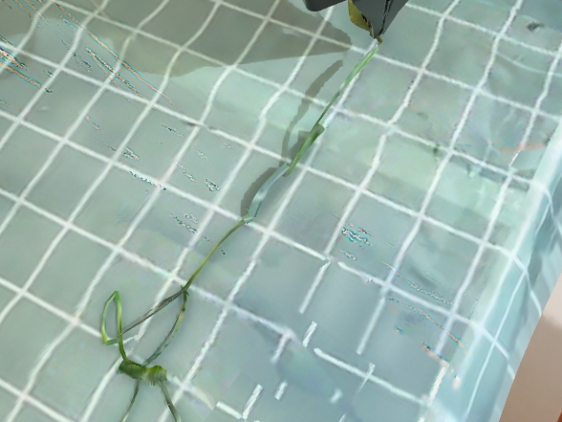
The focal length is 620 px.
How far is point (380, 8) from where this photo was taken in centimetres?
34.7

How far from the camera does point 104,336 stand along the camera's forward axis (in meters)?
0.368

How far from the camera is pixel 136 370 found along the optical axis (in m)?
0.355

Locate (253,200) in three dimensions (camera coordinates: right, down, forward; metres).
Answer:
(-0.016, -0.007, 0.381)

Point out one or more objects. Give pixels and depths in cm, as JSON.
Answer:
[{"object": "green strip", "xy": [155, 376], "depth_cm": 35.3}]

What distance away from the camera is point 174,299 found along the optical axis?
37.0 cm

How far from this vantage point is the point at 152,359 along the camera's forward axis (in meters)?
0.359

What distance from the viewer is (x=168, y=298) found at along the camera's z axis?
0.374m

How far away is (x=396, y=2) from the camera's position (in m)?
0.349

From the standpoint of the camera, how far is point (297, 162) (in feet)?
1.292
